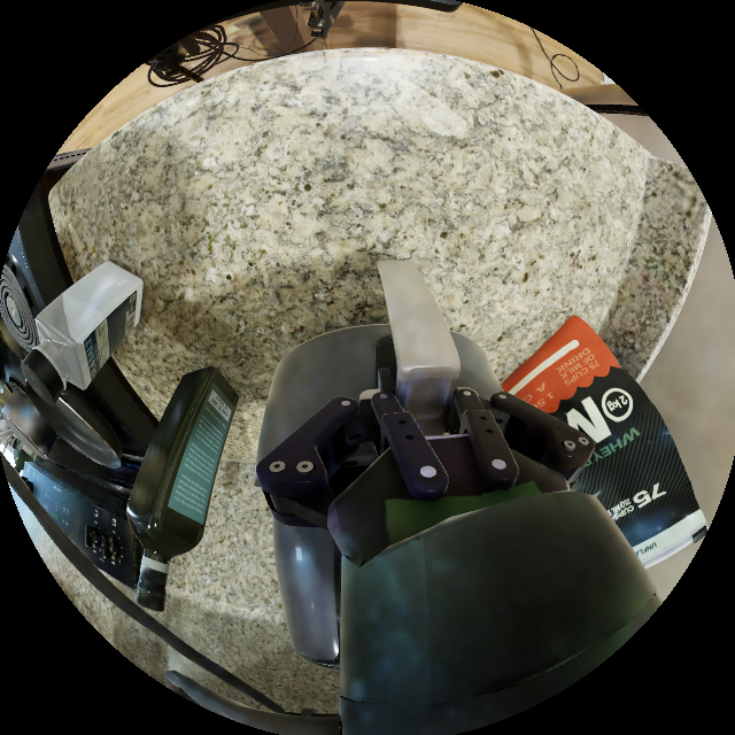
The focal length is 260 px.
Measured from the camera, the dark frying pan near (86, 434) sits behind the translucent container near (80, 340) by 20 cm.
Between the dark green oil bottle near (186, 432) and the surface at (592, 307), the one that lies farther from the camera is the surface at (592, 307).
Looking through the camera, the surface at (340, 223) is about 21 cm away.
Seen from the camera, the surface at (605, 416) lies at a depth of 19 cm.
